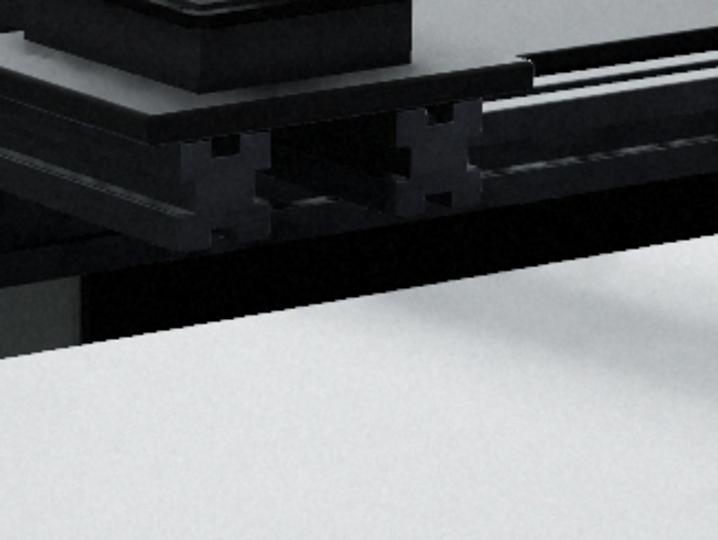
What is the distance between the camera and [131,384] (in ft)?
4.740

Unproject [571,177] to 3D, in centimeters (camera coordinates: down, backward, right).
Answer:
(-2.8, -179.7, 6.4)

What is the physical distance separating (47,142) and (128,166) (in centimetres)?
4.0

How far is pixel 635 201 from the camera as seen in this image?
2.055 metres

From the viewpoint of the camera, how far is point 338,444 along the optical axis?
54.96 inches

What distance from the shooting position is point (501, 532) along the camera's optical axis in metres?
1.328

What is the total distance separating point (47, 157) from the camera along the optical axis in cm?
165.3

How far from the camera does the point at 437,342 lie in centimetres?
148.7

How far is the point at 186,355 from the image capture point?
57.93 inches

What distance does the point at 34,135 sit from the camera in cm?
165.7

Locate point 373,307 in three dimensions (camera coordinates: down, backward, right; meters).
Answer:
(0.009, -1.520, 0.004)

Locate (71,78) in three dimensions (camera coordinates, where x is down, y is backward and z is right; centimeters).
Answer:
(-5.2, -162.6, -7.8)

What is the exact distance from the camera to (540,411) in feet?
4.679
